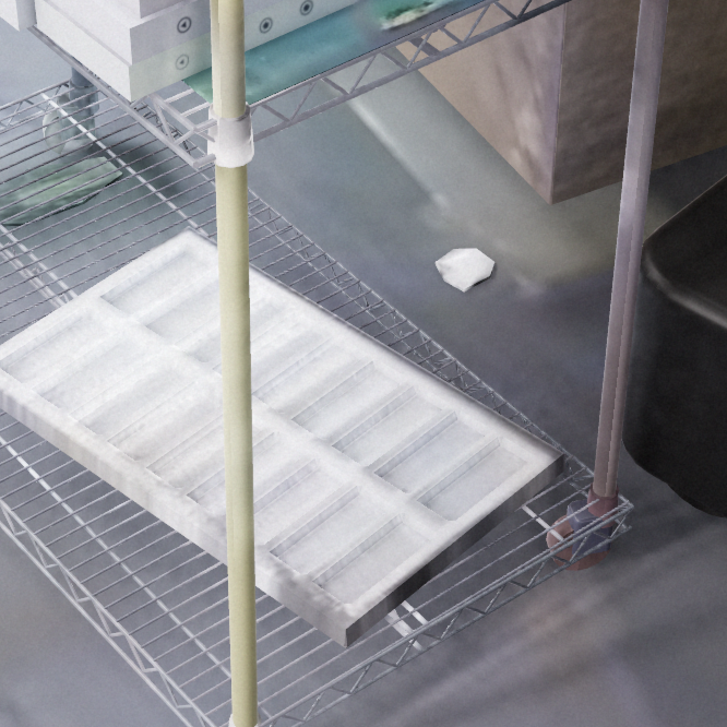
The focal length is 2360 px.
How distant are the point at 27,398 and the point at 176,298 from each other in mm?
205

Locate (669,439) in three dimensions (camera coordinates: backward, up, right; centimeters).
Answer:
(-217.9, -7.0, 28.4)

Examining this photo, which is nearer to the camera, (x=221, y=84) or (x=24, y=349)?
(x=221, y=84)

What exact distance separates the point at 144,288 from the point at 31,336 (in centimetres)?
13.7

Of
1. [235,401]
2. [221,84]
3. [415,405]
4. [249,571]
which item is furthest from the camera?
[415,405]

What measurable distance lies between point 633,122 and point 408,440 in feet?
1.463

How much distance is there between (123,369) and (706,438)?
0.573 metres

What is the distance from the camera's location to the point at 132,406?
2.279m

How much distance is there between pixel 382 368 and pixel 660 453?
295mm

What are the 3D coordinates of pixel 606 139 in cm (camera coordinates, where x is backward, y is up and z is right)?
(-246.3, 23.4, 25.3)

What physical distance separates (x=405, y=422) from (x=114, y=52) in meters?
0.765

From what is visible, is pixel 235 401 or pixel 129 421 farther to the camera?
pixel 129 421

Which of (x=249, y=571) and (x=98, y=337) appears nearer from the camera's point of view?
(x=249, y=571)

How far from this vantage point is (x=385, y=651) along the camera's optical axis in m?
2.065

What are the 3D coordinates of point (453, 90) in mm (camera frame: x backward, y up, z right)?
(-2601, 300, 99)

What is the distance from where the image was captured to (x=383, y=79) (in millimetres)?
1658

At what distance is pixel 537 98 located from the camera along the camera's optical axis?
2431 millimetres

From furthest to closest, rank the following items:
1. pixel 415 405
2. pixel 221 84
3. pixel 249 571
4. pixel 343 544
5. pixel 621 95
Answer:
pixel 621 95 → pixel 415 405 → pixel 343 544 → pixel 249 571 → pixel 221 84

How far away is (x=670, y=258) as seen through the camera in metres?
2.112

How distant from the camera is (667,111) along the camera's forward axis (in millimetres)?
2484

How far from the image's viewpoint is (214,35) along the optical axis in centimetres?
153.3

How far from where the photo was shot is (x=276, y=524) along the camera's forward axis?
2161 mm

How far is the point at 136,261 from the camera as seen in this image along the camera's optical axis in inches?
95.67
